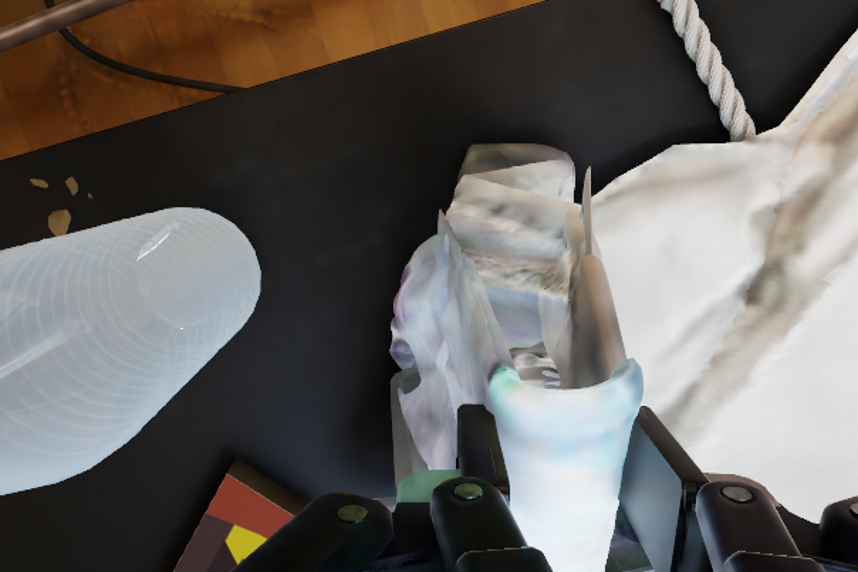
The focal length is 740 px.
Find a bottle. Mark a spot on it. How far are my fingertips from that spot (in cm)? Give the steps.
Where the fingertips would meet: at (555, 443), depth ≈ 16.7 cm
Bottle: at (122, 310), depth ≈ 18.5 cm
Forward = object depth − fingertip depth = 18.5 − 16.7 = 1.8 cm
Right of the fingertips ≈ -10.5 cm
Down from the fingertips ≈ -2.9 cm
Distance = √(forward² + right² + down²) = √(1.8² + (-10.5)² + (-2.9)²) = 11.0 cm
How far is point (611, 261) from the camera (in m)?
0.306
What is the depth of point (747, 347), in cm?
29.1
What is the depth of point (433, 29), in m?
0.753
